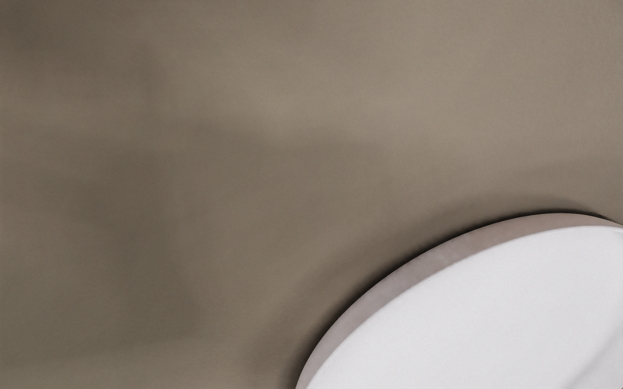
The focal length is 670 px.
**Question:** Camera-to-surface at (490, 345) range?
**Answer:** 30.4 cm

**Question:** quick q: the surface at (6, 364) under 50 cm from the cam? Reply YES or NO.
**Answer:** YES

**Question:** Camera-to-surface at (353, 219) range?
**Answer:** 22.8 cm

